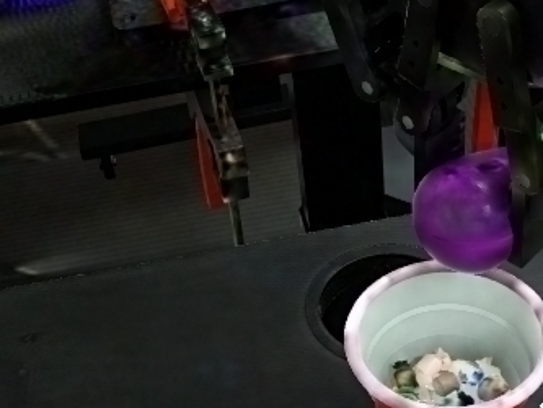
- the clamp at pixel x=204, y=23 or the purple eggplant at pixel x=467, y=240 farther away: the clamp
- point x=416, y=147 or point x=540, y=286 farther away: point x=540, y=286
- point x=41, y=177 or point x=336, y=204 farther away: point x=41, y=177
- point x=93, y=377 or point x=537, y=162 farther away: point x=93, y=377
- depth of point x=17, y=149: 1935 mm
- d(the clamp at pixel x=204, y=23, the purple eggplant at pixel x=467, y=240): 337 mm
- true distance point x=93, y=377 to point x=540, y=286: 231 mm
